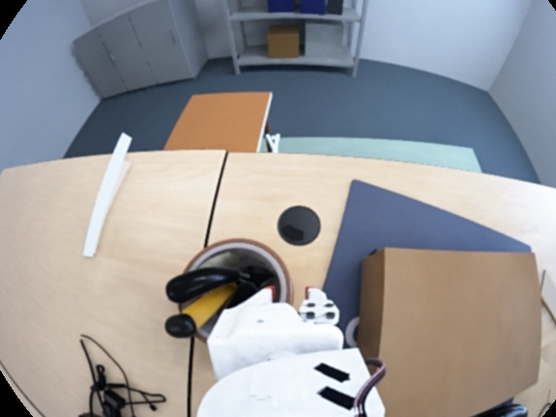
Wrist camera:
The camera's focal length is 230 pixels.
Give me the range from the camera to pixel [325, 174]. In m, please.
0.319 m
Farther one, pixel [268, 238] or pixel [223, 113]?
pixel [223, 113]
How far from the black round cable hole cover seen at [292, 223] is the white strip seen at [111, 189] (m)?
0.324 m
